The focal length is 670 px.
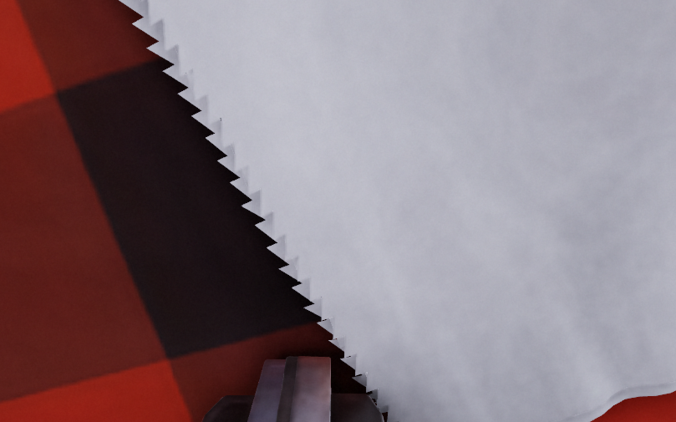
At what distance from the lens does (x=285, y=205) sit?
78 mm

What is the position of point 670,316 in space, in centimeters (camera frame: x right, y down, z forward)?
(4.0, 1.3, 7.9)

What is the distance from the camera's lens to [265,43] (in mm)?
72

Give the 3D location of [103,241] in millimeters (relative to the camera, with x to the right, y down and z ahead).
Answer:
(-33, 4, 92)

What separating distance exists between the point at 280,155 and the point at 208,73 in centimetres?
1.2

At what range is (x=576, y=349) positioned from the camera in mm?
83

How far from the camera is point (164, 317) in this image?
0.316 ft

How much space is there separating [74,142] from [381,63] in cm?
4.3

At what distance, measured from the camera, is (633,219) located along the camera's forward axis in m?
0.07

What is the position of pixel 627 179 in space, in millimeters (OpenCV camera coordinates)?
(31, -3, 72)

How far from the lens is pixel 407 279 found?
79 mm

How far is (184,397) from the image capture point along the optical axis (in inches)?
3.97

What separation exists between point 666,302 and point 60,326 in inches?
3.23

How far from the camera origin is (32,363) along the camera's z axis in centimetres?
10.0

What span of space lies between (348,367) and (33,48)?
60 millimetres

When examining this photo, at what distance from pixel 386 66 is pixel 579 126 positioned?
0.84 inches

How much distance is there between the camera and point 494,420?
87mm

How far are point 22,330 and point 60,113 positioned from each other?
0.111 ft
